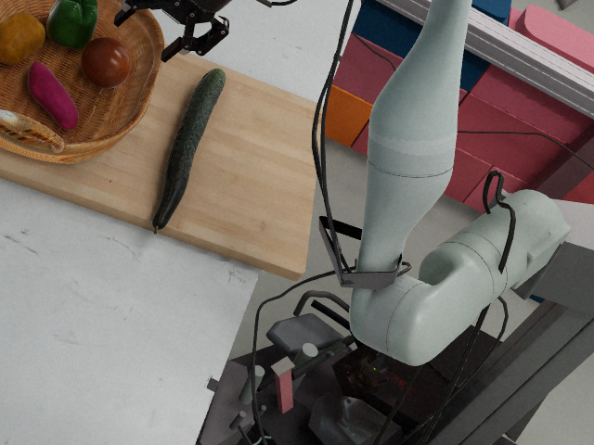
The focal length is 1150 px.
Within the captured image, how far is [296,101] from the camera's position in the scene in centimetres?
182.1

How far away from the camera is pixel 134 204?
155.5 cm

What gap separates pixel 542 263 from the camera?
57.31 inches

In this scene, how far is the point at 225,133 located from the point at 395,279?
1.694 ft

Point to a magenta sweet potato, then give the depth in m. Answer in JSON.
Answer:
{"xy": [40, 86], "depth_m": 1.560}

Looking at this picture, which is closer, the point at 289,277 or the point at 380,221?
the point at 380,221

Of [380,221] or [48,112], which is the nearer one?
[380,221]

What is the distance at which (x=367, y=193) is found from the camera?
1.227m

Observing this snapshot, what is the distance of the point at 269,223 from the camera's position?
163.5cm

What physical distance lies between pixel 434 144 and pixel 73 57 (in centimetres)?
70.0

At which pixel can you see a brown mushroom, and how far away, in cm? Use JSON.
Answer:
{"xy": [113, 57], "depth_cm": 161.1}

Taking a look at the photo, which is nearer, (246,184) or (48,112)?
(48,112)

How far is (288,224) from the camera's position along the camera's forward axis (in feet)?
5.411

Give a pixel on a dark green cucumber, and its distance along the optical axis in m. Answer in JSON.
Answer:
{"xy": [213, 90], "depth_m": 1.705}

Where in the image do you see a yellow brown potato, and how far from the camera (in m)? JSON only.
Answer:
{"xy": [9, 33], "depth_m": 1.571}

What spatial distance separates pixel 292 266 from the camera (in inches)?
63.14

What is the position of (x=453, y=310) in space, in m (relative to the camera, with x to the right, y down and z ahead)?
(0.174, 0.098, 1.286)

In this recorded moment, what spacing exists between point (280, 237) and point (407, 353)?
1.372 ft

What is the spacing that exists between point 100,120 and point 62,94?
72 mm

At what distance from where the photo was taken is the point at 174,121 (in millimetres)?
1683

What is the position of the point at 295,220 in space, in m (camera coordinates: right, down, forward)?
(-0.002, -0.003, 1.661)
